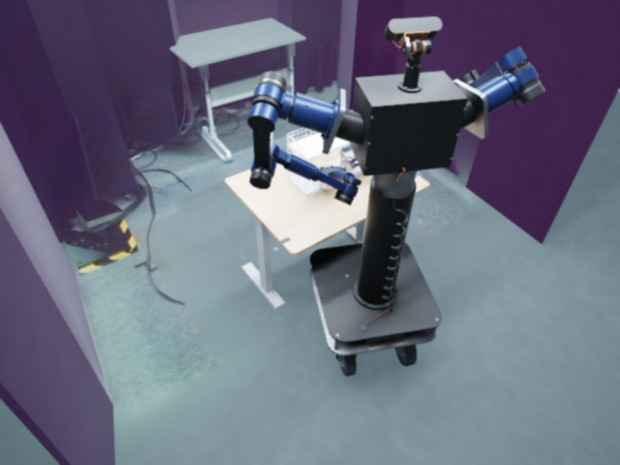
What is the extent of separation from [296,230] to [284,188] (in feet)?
0.946

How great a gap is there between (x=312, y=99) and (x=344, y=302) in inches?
36.95

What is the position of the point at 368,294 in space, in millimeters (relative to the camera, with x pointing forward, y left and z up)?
(1985, -244, -260)

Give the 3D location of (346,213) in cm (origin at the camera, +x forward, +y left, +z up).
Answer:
(209.7, -16.0, 8.3)

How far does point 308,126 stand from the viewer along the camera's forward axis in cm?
143.8

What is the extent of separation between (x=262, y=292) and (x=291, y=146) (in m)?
0.834

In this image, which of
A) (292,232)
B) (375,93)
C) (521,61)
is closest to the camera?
(375,93)

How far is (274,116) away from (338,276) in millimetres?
955

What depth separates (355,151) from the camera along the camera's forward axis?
1569 millimetres

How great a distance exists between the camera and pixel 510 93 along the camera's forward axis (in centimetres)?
150.7

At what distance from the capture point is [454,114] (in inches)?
55.32

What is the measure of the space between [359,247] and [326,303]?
14.81 inches

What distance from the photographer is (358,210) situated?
6.930 feet

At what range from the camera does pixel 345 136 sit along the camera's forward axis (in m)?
1.451

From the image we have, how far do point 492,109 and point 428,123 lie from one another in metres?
0.264

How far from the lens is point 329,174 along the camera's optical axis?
1.954m

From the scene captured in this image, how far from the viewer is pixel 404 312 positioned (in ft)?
6.572

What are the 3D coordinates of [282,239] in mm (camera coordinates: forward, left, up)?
(1973, 114, -30)

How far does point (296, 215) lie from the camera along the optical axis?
2083 millimetres

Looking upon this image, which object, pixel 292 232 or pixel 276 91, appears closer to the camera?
pixel 276 91

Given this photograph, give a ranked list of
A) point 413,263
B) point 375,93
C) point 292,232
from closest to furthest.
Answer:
point 375,93 < point 292,232 < point 413,263

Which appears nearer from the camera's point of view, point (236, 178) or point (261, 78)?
point (261, 78)
